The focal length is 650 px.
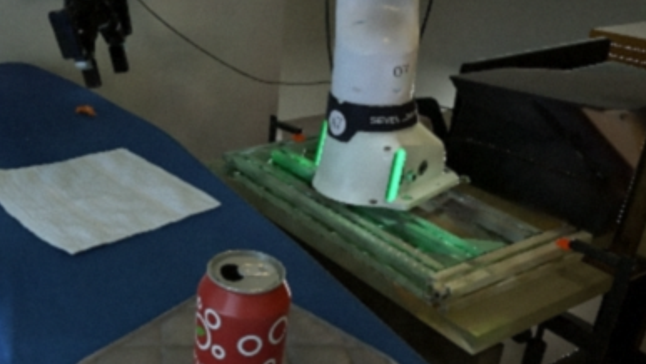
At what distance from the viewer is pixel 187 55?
160.5 centimetres

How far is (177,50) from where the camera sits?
5.193ft

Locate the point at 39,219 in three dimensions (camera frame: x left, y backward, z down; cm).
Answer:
(32.8, -70.7, 4.3)

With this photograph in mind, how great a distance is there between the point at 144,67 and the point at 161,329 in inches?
43.68

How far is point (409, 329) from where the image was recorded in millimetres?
863

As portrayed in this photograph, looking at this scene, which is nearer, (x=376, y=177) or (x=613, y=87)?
(x=376, y=177)

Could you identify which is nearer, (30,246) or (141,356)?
(141,356)

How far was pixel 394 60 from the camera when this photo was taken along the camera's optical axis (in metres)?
0.87

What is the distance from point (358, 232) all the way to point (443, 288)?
0.14 metres

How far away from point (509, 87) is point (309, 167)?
323 mm

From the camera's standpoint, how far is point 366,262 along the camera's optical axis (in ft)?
2.93

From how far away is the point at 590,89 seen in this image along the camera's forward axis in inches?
40.95

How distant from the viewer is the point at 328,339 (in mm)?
571

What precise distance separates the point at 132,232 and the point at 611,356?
1.54 meters

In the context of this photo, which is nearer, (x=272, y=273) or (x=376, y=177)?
(x=272, y=273)

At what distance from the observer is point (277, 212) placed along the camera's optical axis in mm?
1028

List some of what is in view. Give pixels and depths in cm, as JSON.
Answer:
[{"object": "red can", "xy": [229, 294], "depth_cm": 41.3}, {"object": "white towel", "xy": [50, 199], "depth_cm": 75.5}]

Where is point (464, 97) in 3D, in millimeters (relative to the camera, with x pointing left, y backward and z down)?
(-223, -1126, -136)
